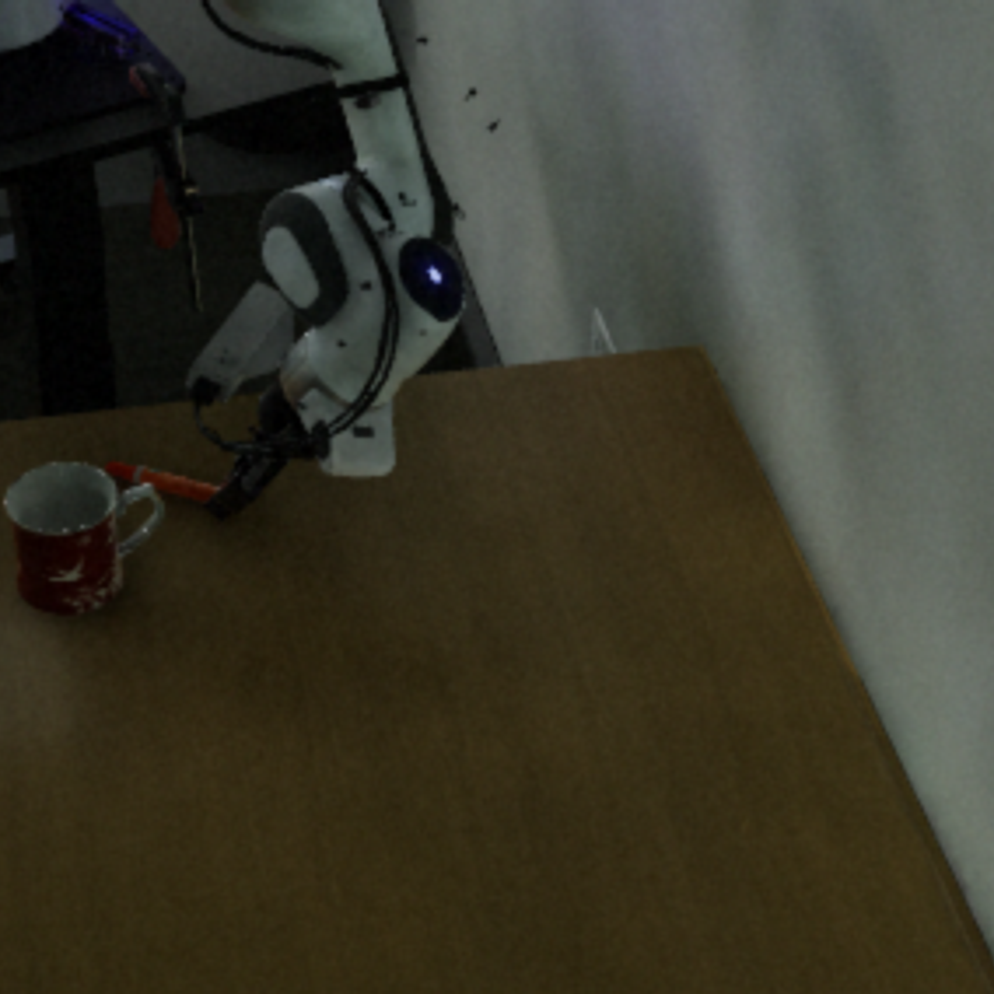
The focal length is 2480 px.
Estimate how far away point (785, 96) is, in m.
2.093
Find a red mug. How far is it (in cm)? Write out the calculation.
Location: (82, 516)
Edges: (77, 462), (100, 608)
Span in the image = sqrt((100 - 77)^2 + (608 - 462)^2) = 148 px
Actual span: about 12.6 cm
Depth = focal length * actual span / span in the image = 2480 * 12.6 / 148 = 211.1 cm
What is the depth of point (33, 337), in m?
2.535
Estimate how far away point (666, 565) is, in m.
2.174
